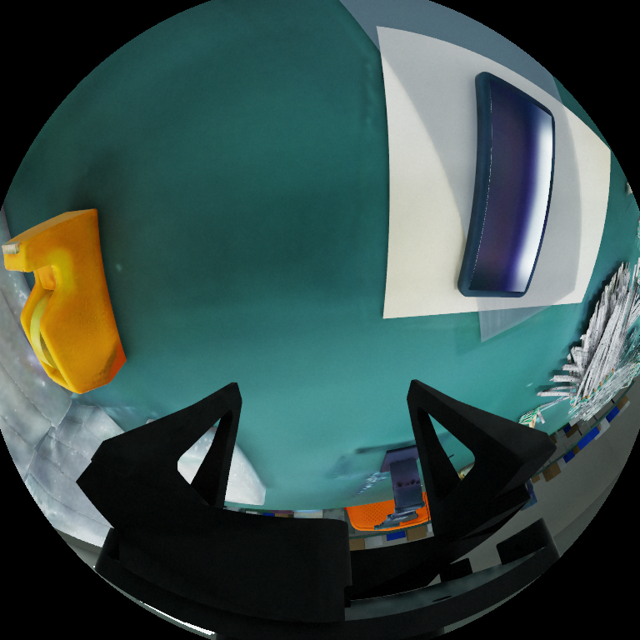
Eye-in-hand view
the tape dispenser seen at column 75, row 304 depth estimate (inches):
4
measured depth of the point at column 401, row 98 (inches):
3
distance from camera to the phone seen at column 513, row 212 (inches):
4
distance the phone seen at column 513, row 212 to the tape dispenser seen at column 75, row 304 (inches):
13
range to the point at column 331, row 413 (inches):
9
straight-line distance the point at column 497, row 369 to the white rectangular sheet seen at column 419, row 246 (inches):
8
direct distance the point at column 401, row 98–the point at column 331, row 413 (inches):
11
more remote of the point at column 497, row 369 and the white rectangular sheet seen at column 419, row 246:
point at column 497, row 369
